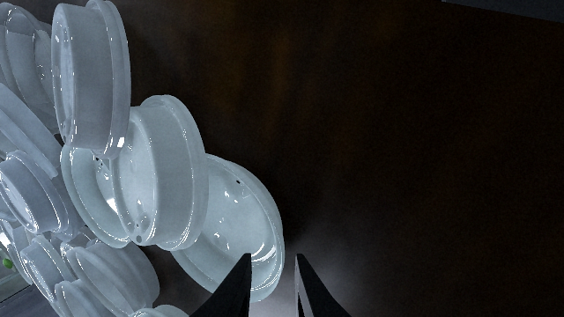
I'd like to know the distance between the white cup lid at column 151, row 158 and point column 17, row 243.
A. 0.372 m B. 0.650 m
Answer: A. 0.372 m
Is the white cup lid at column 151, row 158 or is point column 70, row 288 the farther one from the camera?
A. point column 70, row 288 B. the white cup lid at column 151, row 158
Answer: A. point column 70, row 288
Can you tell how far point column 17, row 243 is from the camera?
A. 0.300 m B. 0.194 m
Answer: A. 0.300 m
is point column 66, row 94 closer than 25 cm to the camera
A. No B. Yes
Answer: B. Yes
